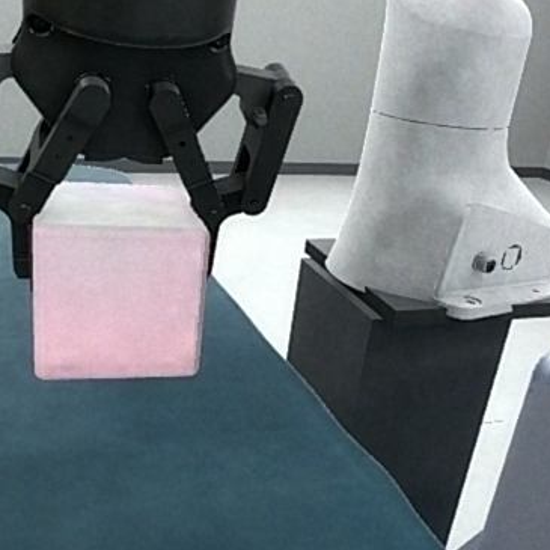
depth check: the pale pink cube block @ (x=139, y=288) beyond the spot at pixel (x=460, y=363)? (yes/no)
No
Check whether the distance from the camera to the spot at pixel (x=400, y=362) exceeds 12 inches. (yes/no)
Yes
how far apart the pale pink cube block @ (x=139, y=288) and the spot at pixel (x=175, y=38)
The straight-line distance between the pale pink cube block @ (x=139, y=288) and the spot at pixel (x=175, y=38) is 4.0 inches.
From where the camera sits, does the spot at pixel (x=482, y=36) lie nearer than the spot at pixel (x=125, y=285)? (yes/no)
No
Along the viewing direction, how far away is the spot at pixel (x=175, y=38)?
The distance between the lens and the spot at pixel (x=175, y=38) is 8.9 inches.
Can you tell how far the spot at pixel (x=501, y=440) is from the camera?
The spot at pixel (x=501, y=440) is at a depth of 70.6 inches.
